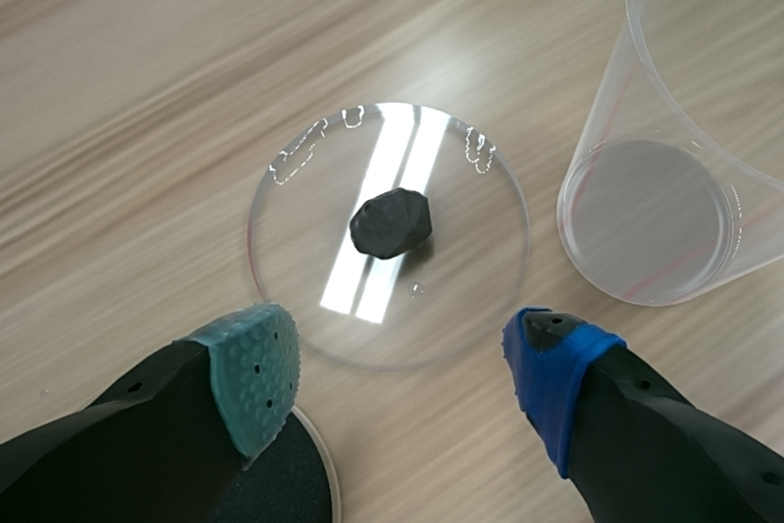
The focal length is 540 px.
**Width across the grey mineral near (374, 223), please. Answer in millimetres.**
27

